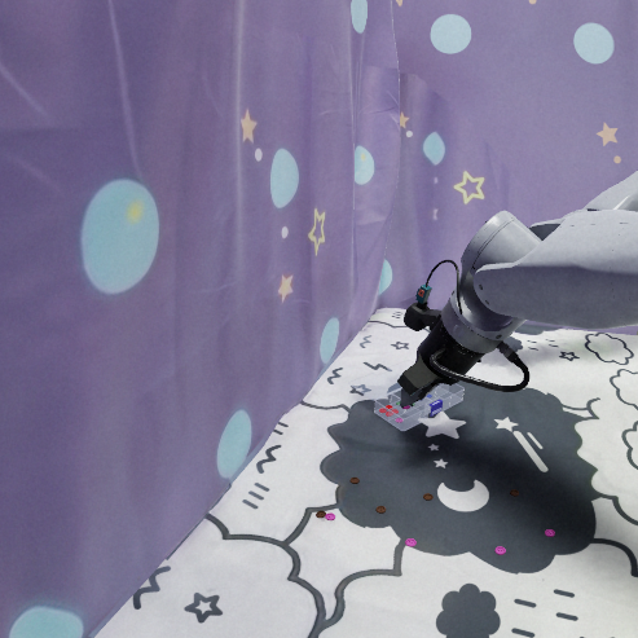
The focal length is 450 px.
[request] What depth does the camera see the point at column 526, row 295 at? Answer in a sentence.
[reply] Its depth is about 14.5 inches.
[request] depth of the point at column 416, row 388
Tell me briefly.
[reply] 19.3 inches from the camera.
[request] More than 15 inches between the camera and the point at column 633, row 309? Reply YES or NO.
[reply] NO.
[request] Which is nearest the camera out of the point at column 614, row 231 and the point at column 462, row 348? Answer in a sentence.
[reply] The point at column 614, row 231 is closest.
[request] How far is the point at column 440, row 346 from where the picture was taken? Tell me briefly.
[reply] Estimated at 19.4 inches.
